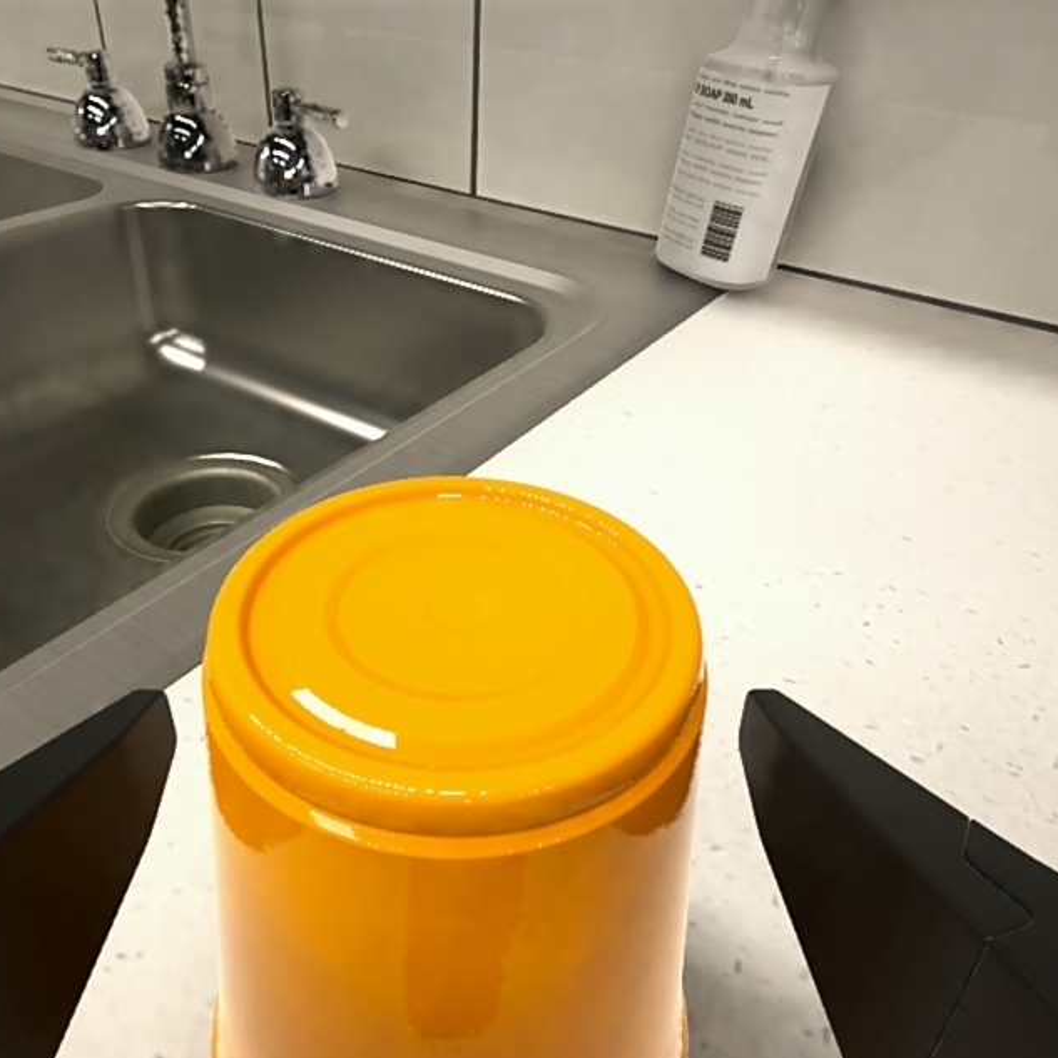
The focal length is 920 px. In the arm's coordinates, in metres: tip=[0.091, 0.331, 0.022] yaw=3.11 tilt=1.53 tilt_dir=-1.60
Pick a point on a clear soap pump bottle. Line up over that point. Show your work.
Clear soap pump bottle: at (754, 101)
Spot straight below the gripper: (451, 1041)
Offset right in the picture ≈ 0.136 m
Offset up in the picture ≈ 0.408 m
Picture right, in the arm's axes = (cos(yaw), sin(yaw)) = (cos(3.11), sin(3.11)) = (-1.000, 0.032)
Picture up, in the arm's axes = (-sin(yaw), cos(yaw)) = (-0.032, -1.000)
Move = offset right × picture right + offset up × picture up = 0.136 × (-1.000, 0.032) + 0.408 × (-0.032, -1.000) = (-0.149, -0.404) m
Goal = tip + move = (0.091, 0.331) + (-0.149, -0.404) = (-0.058, -0.073) m
Distance to move = √((-0.149)² + (-0.404)²) = 0.431 m
Lined up already (within 0.02 m)? 0.431 ≥ 0.02, so no
